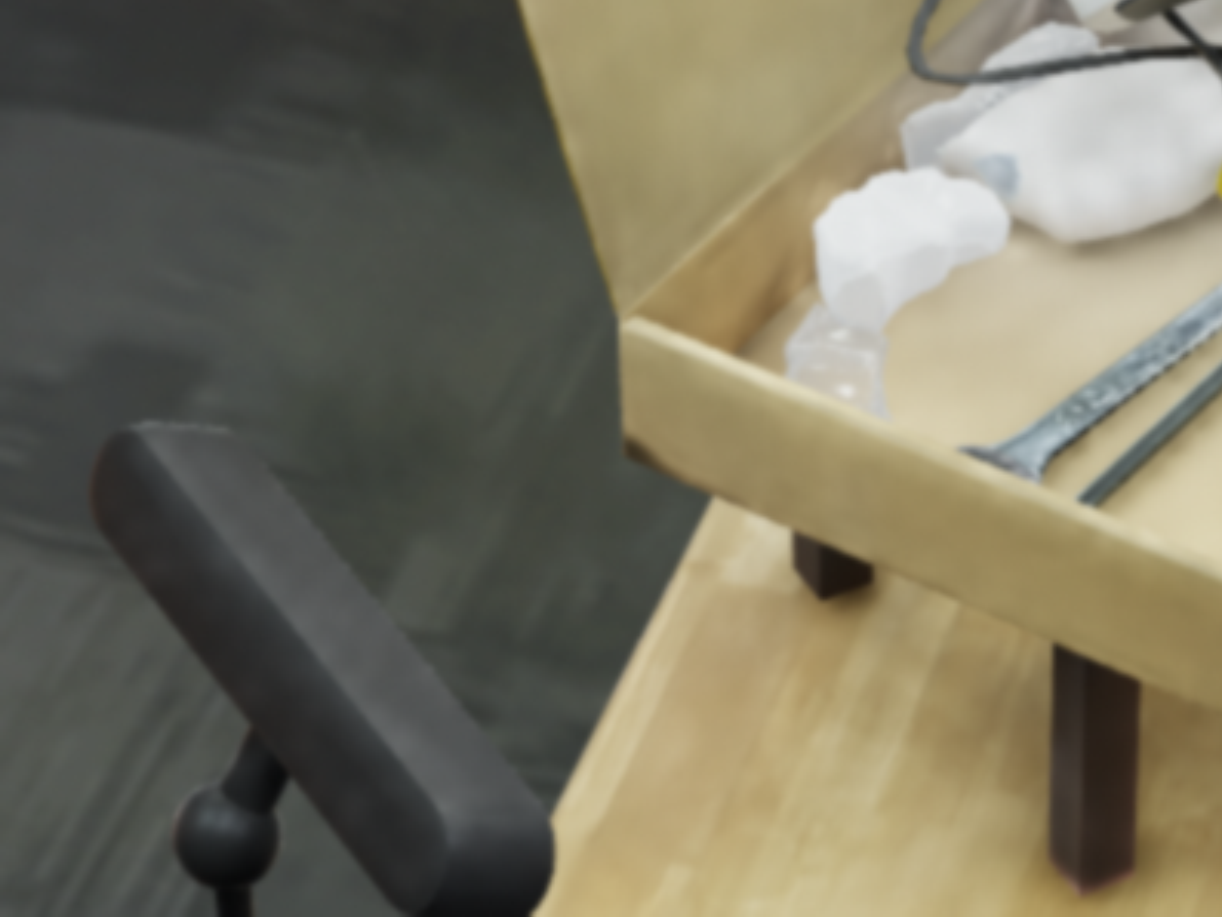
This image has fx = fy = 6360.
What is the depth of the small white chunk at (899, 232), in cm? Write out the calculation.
Physical size ≈ 3.8 cm
Endpoints: (867, 184), (934, 286)
Size in pixels = √((934 − 867)² + (286 − 184)²) = 122 px
Distance = focal length × physical size ÷ size in pixels = 6360 × 3.8 ÷ 122 = 198.1 cm
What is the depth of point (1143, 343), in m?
1.93
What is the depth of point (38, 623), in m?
3.17
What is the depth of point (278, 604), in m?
1.45
